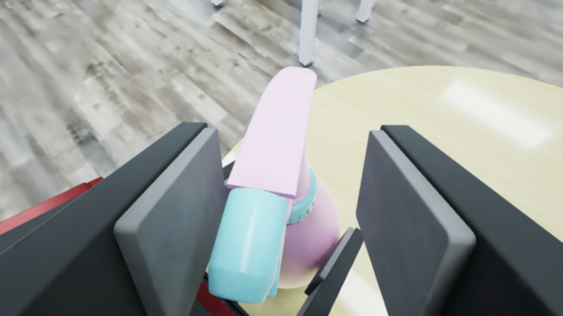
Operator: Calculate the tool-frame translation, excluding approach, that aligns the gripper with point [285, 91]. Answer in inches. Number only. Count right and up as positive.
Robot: (-0.1, 0.7)
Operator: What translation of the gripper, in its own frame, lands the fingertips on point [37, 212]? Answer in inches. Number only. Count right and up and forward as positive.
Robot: (-4.1, -1.2, 0.7)
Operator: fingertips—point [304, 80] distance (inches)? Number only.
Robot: 1.3
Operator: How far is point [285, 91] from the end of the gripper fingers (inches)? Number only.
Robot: 1.0
